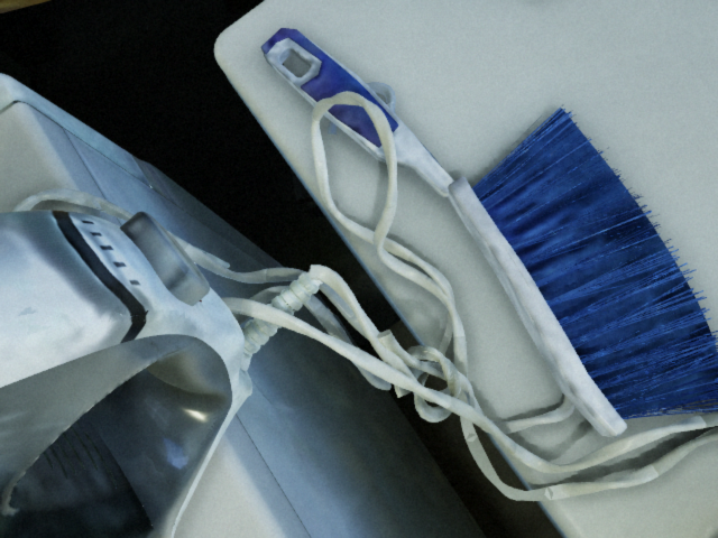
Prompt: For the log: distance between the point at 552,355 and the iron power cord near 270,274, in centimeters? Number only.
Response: 14.4

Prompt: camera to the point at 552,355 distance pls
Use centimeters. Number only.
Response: 33.1

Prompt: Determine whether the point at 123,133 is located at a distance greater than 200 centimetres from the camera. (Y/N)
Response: N.

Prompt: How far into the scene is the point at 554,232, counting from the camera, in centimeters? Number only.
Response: 35.2

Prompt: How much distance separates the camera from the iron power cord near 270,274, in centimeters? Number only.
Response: 31.7

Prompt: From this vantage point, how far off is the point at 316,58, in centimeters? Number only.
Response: 39.1

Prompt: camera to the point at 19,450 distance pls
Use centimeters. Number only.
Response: 14.8

